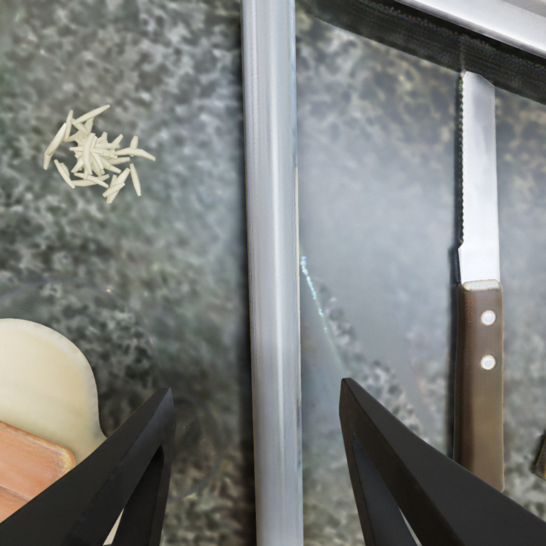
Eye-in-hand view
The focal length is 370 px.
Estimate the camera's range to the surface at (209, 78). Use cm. 17.2
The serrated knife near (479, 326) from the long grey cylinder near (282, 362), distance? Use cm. 9.8
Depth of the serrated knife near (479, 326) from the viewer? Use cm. 17.7
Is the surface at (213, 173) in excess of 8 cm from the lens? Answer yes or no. yes
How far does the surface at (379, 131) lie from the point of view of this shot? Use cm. 17.7
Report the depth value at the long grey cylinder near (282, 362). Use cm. 16.3
